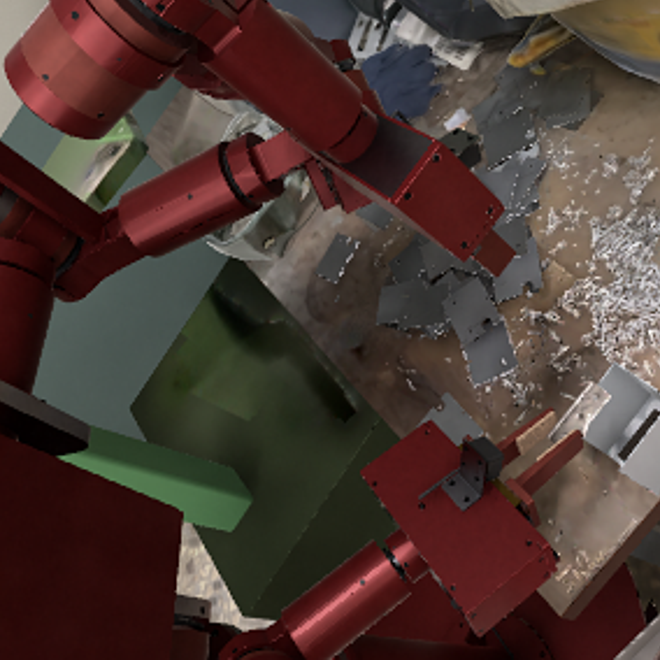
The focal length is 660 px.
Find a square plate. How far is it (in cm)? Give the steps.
Pixel: (493, 145)
Opposite edges: (485, 149), (533, 123)
Span in the image = sqrt((533 - 485)^2 + (149 - 123)^2) = 55 px
Physical span: about 7.3 cm
Distance = focal length * physical span / span in the image = 660 * 7.3 / 55 = 87.6 cm
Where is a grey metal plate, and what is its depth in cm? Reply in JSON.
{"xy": [505, 282], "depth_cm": 80.8}
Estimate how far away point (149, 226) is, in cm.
63.1
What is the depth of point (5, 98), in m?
1.80
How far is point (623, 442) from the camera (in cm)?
64.9
